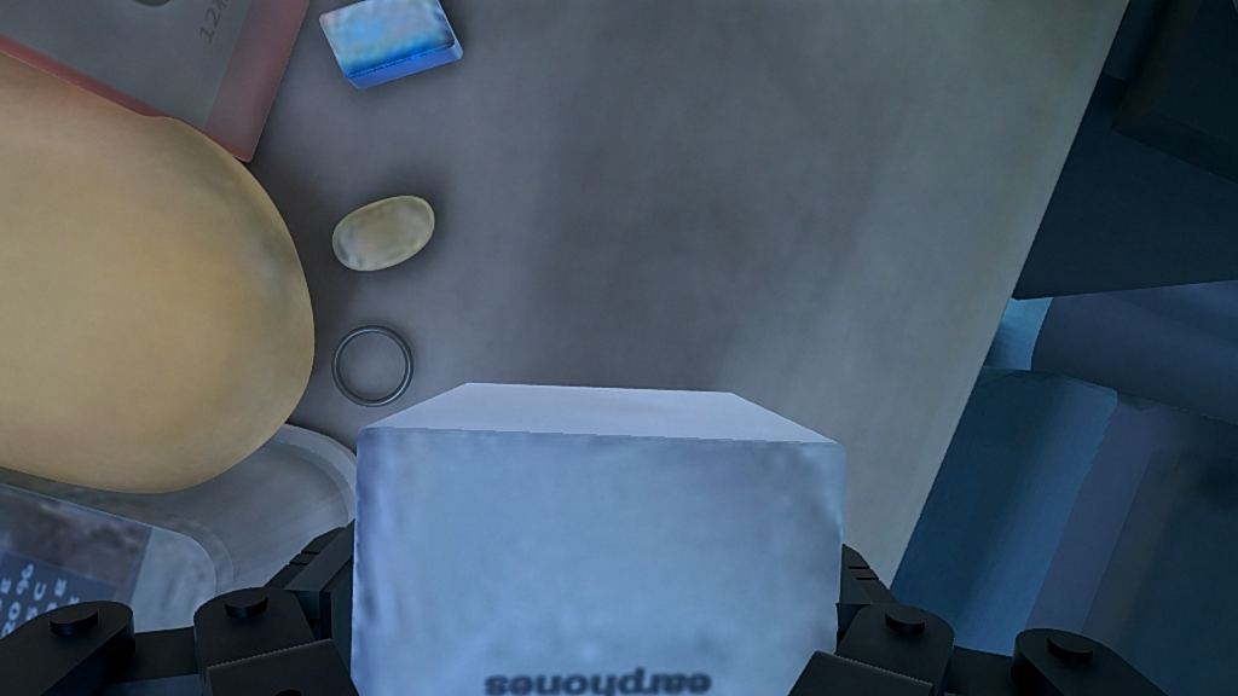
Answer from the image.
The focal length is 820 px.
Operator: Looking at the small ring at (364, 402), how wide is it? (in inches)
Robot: 1.0 inches
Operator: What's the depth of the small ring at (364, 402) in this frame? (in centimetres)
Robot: 25.2 centimetres
